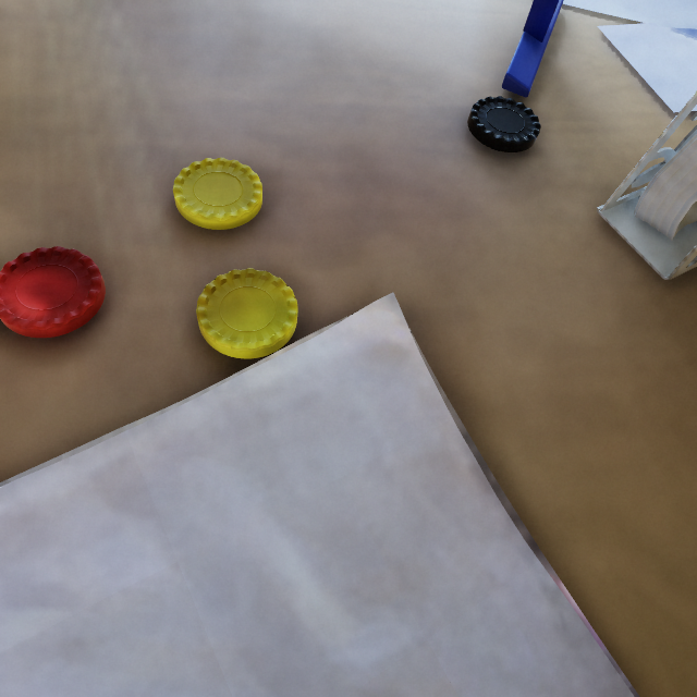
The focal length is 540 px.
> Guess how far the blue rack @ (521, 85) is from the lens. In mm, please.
From where the picture was taken, the blue rack @ (521, 85) is about 250 millimeters away.
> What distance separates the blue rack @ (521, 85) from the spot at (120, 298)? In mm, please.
The spot at (120, 298) lies at a distance from the blue rack @ (521, 85) of about 201 millimeters.
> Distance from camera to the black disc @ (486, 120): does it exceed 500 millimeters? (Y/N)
N
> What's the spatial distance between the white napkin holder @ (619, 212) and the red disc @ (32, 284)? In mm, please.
Measured point to point, the white napkin holder @ (619, 212) and the red disc @ (32, 284) are 215 millimeters apart.
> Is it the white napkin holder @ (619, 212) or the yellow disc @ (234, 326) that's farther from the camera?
Of the white napkin holder @ (619, 212) and the yellow disc @ (234, 326), the more distant from the viewpoint is the white napkin holder.
